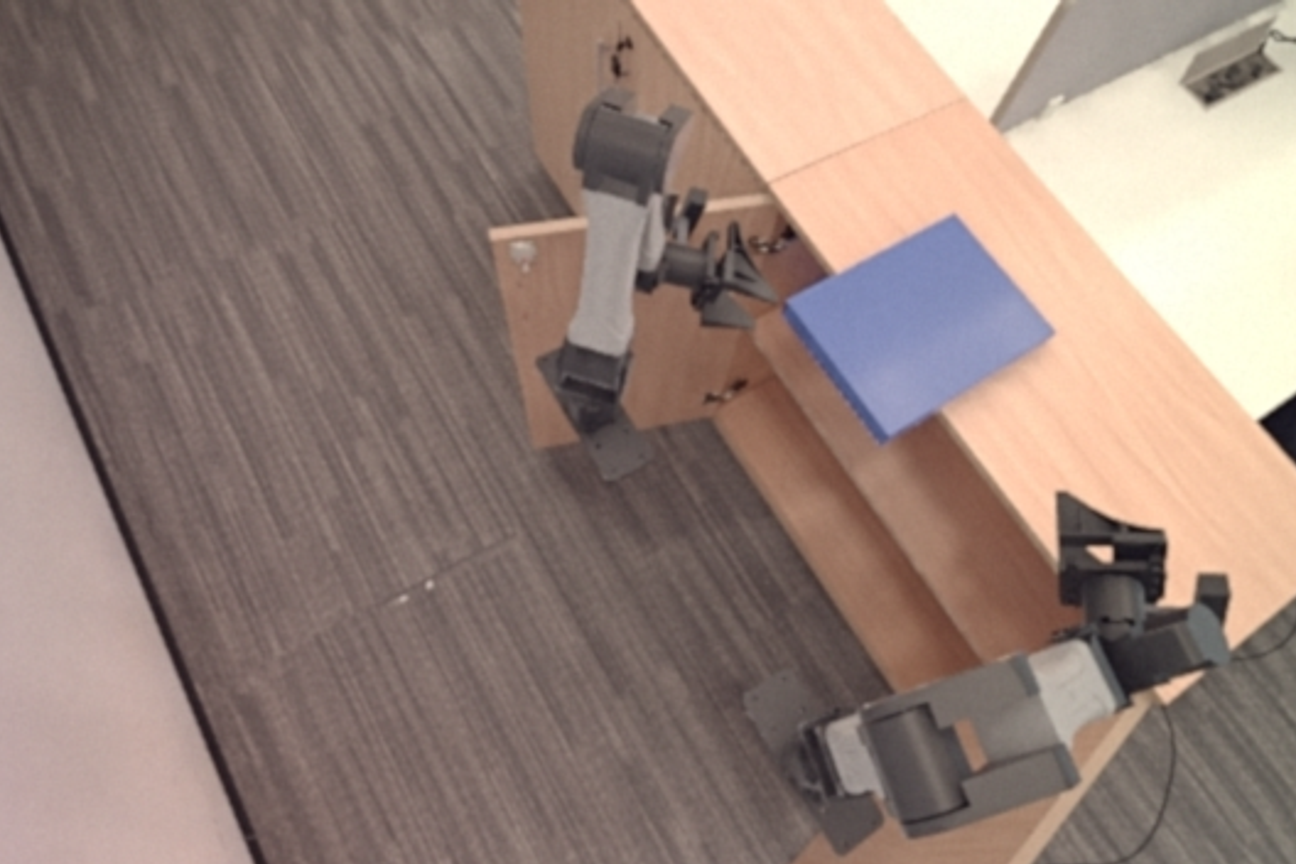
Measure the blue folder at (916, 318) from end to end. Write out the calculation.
Physical span ≈ 24.2 cm
Edges: (875, 252), (963, 394)
Span in pixels = √((963 - 875)² + (394 - 252)²) = 167 px
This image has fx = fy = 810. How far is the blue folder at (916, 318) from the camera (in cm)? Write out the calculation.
Distance from the camera = focal length × physical span / span in pixels = 810 × 24.2 / 167 = 117.4 cm
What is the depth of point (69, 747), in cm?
116.9
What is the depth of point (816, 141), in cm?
127.6
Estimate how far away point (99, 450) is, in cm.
182.6
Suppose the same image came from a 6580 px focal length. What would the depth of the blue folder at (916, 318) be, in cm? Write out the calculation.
Distance from the camera = focal length × physical span / span in pixels = 6580 × 24.2 / 167 = 953.5 cm
